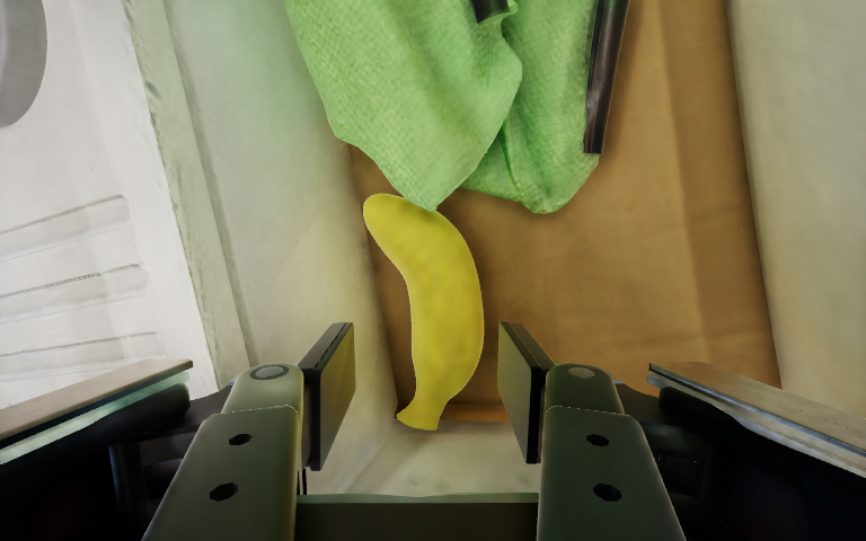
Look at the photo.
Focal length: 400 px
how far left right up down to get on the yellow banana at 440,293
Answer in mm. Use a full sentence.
In the plane normal to the approach direction, the tool must move to align with the yellow banana by 5 mm to the right and 14 mm up.
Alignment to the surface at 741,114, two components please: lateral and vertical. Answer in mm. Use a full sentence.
Aiming the tool tip at the surface at 741,114 without moving forward requires 102 mm to the right and 75 mm up.
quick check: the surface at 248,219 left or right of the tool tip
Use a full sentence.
With respect to the fingers, the surface at 248,219 is located on the left.
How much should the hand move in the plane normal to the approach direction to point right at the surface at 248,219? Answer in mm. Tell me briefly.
Move 55 mm to the left and 41 mm up.
